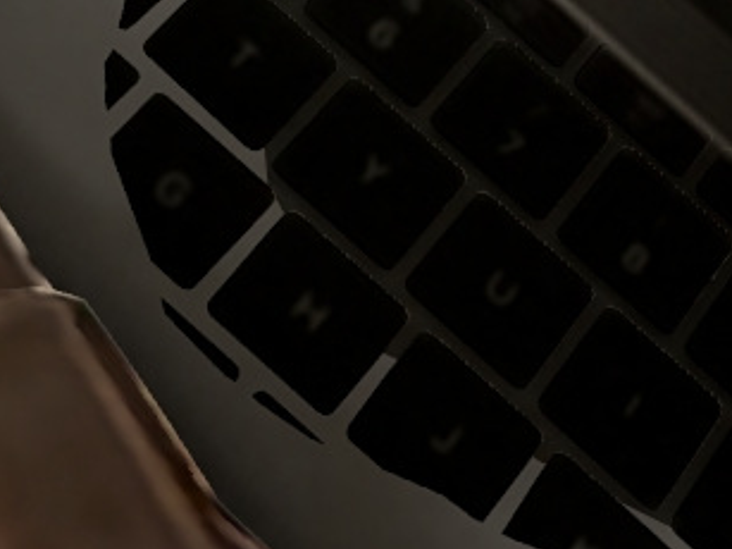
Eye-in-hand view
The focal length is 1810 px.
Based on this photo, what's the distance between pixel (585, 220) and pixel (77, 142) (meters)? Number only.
0.059
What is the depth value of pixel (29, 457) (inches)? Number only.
6.1
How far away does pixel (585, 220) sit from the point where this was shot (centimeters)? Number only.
20.6
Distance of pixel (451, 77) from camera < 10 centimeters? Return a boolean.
false
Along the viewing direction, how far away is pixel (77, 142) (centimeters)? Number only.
18.4
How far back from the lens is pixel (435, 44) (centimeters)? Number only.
20.7
